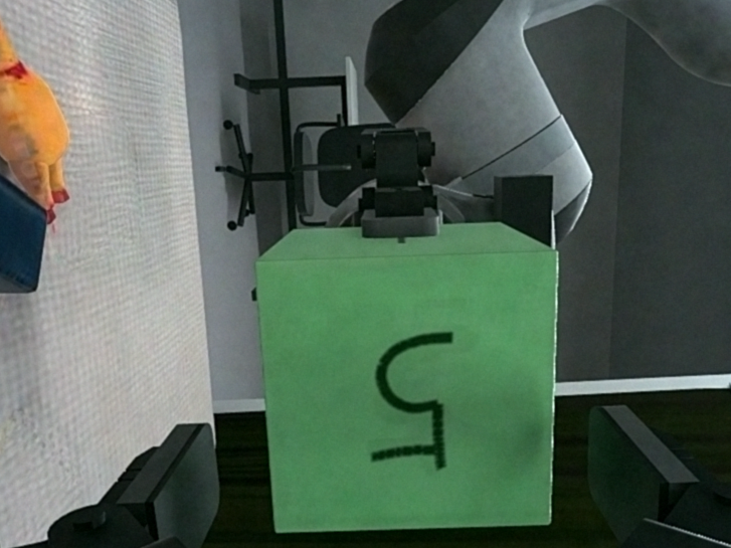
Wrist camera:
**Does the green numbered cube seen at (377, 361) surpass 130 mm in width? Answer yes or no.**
no

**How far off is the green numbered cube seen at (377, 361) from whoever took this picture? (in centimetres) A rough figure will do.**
15

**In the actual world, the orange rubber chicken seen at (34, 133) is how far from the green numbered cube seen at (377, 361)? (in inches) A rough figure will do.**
14

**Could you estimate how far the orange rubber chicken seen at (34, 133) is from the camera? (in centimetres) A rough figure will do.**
41

